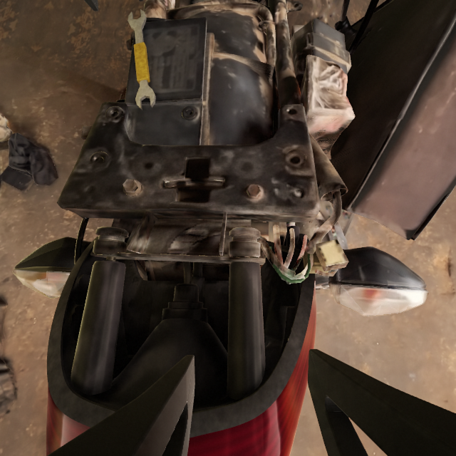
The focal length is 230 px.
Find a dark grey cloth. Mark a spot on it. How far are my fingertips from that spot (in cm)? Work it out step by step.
Where the fingertips would meet: pixel (251, 368), depth ≈ 8.6 cm
Dark grey cloth: pixel (32, 161), depth ≈ 102.6 cm
Ahead = object depth − fingertip depth = 102.6 − 8.6 = 94.0 cm
Right of the fingertips ≈ -86.3 cm
Down from the fingertips ≈ -34.3 cm
Total distance = √(ahead² + right² + down²) = √(94.0² + (-86.3)² + (-34.3)²) = 132.1 cm
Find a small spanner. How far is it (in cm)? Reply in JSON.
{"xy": [136, 24], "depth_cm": 25.6}
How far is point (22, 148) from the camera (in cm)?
99.3
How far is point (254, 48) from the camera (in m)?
0.29
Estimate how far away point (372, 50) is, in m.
0.39
